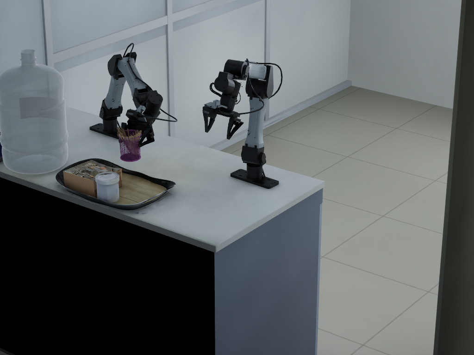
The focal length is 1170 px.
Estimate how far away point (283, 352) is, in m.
4.674
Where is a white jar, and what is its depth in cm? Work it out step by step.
Pixel: (112, 195)
Endpoints: (97, 193), (118, 192)
Span in pixels = sqrt((118 - 97)**2 + (193 - 192)**2) = 21 px
Real span ~ 8.1 cm
Depth = focal length * real span / span in pixels = 1170 * 8.1 / 21 = 451.3 cm
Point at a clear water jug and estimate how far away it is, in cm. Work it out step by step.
Pixel: (34, 147)
Endpoints: (34, 49), (34, 174)
Span in pixels = 174 - 49 = 125 px
Real span ~ 48.9 cm
Depth = focal length * real span / span in pixels = 1170 * 48.9 / 125 = 457.7 cm
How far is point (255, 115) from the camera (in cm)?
447.4
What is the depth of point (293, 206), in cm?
445.7
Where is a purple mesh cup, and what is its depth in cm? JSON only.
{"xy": [123, 157], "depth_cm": 450.8}
